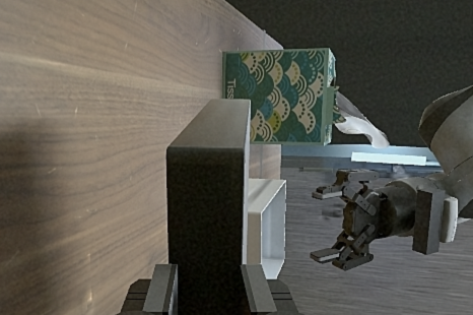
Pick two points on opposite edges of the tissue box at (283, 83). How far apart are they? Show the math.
Physical size: about 11.2 cm
Opposite edges: (282, 49), (285, 145)
Size in pixels = sqrt((285 - 282)^2 + (145 - 49)^2) = 96 px
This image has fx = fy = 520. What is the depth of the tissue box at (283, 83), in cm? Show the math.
Depth = focal length * physical size / size in pixels = 520 * 11.2 / 96 = 60.7 cm
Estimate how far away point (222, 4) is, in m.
0.63
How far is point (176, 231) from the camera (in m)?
0.16
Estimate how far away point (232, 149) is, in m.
0.15
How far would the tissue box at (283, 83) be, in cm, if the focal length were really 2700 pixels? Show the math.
Depth = focal length * physical size / size in pixels = 2700 * 11.2 / 96 = 315.0 cm
